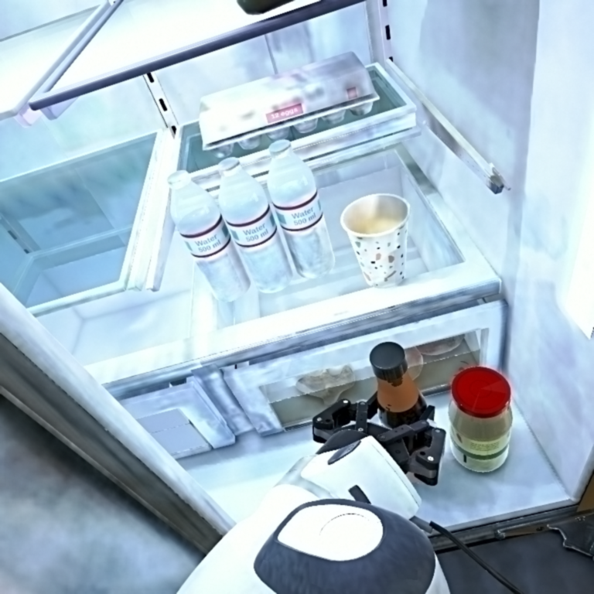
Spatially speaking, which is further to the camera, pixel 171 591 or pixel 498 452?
pixel 498 452

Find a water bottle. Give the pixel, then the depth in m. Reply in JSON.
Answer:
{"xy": [308, 247], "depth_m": 0.634}

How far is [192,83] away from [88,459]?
64.9 centimetres

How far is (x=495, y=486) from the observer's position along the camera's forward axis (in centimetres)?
60.4

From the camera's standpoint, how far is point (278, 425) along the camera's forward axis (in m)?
0.73

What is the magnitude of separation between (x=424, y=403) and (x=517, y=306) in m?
0.17

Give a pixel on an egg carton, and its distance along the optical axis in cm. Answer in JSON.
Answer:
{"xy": [278, 102], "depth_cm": 60.6}

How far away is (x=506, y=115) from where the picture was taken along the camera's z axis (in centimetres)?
45.7

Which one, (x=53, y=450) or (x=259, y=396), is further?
(x=259, y=396)

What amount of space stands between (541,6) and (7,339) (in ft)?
1.46

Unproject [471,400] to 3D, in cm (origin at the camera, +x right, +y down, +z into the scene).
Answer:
(20.4, 12.1, 53.0)

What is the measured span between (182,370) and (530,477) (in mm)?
490

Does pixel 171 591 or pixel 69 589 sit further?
pixel 171 591

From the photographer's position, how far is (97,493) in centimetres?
34.1

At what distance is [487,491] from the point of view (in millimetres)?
603

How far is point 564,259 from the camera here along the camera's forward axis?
0.43m

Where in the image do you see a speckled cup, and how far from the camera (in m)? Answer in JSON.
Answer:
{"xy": [380, 261], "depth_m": 0.585}

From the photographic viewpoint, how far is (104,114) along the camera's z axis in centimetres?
79.0

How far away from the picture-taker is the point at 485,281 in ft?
1.94

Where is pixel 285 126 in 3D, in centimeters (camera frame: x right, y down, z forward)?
(-1.5, -23.4, 62.2)

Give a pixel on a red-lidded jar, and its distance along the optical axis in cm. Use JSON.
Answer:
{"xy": [488, 449], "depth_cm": 56.5}
